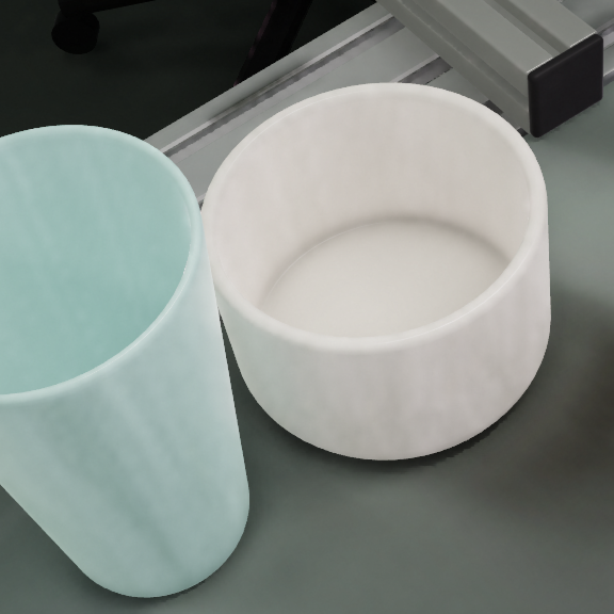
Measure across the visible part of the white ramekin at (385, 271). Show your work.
True size ≈ 11.4 cm
Edges: (353, 86), (418, 456)
Apparent size = sqrt((418 - 353)^2 + (456 - 86)^2) = 376 px
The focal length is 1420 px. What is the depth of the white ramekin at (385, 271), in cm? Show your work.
Depth = focal length * true size / apparent size = 1420 * 11.4 / 376 = 43.1 cm
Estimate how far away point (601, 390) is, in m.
0.429
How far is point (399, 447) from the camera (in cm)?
41.6
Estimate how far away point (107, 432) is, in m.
0.330
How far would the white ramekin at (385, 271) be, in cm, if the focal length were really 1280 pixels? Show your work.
Depth = focal length * true size / apparent size = 1280 * 11.4 / 376 = 38.8 cm
